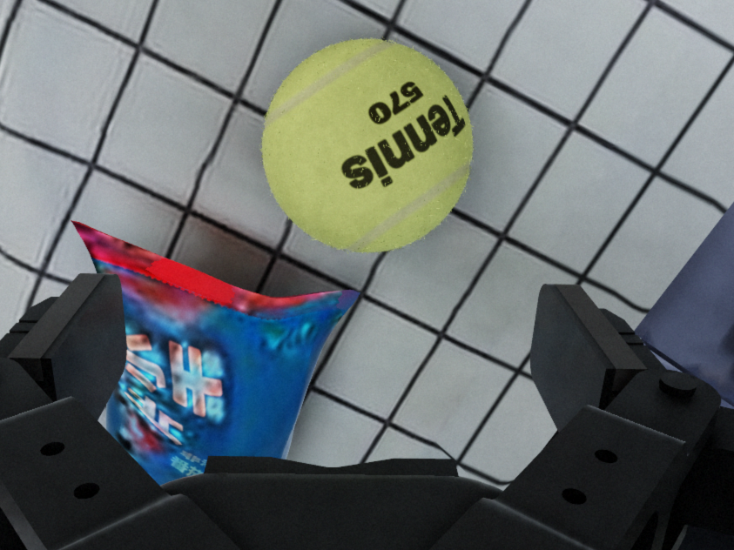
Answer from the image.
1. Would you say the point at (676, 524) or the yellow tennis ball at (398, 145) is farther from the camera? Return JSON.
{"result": "yellow tennis ball at (398, 145)"}
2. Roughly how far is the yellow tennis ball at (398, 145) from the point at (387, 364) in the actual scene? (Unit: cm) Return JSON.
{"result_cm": 12.7}
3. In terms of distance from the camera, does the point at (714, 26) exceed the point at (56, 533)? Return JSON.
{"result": true}
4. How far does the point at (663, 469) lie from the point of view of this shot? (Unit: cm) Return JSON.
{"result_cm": 7.9}
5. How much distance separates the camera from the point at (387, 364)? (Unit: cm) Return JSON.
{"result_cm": 30.3}
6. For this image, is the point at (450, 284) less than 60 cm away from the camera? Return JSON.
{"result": true}
